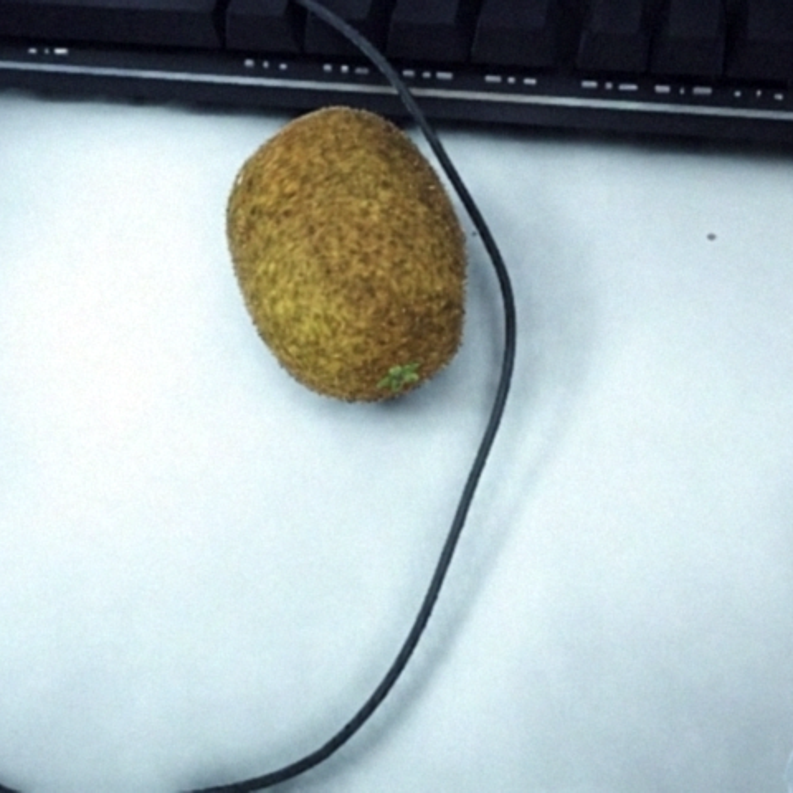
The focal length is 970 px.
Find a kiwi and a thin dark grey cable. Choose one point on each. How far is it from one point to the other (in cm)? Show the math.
Kiwi: at (304, 263), depth: about 21.0 cm
Thin dark grey cable: at (288, 770), depth: about 20.8 cm
Offset in the image plane: about 10.9 cm
Depth offset = 21.0 - 20.8 = 0.2 cm
Straight-line distance = sqrt(offset in the image plane^2 + depth offset^2) = sqrt(10.9^2 + 0.2^2) = 10.9 cm
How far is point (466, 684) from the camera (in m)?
0.219
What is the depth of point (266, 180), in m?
0.225
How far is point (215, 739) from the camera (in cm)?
22.0
